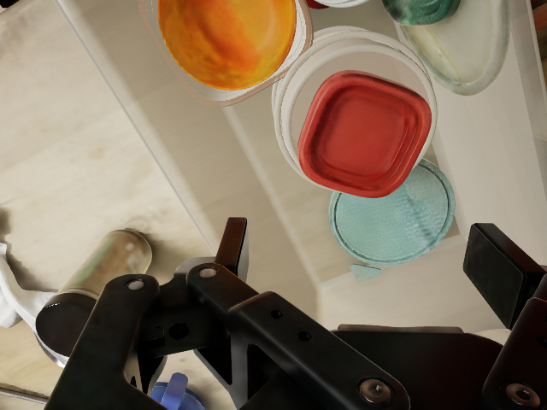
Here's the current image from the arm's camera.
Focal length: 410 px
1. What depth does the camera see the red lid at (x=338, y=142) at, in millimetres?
I'd estimate 230 mm.
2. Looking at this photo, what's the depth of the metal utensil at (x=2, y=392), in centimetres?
I'd say 44.4 cm.
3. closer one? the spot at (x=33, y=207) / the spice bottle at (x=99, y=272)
The spice bottle at (x=99, y=272).
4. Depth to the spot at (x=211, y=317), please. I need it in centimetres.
It's 11.2 cm away.
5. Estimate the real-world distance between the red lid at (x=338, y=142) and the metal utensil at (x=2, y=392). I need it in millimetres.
Estimated: 462 mm.
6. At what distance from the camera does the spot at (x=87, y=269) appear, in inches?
Its depth is about 11.9 in.
